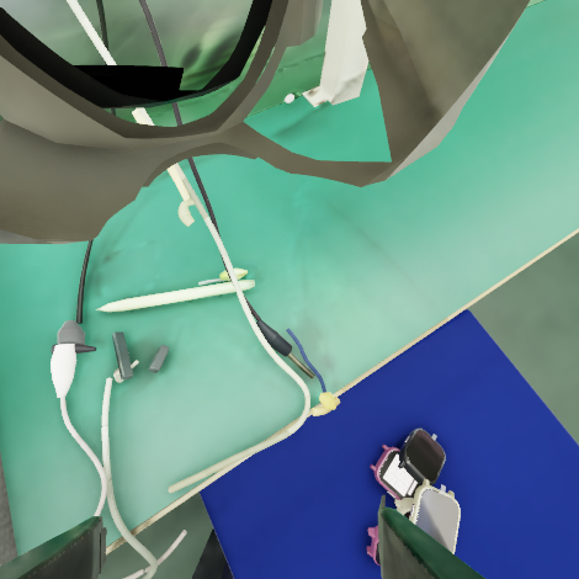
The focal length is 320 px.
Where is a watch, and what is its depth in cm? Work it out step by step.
Position in the image: (417, 450)
Endpoints: (401, 448), (442, 468)
Span in pixels = √((442 - 401)² + (468 - 448)²) = 46 px
Physical span ≈ 4.6 cm
Depth = focal length · physical span / span in pixels = 320 · 4.6 / 46 = 32.0 cm
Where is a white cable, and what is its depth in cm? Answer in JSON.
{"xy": [210, 223], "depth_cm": 26.2}
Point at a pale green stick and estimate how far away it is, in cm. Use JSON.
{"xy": [213, 291], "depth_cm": 31.1}
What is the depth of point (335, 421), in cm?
36.9
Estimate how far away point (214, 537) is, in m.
0.654
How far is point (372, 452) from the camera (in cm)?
35.8
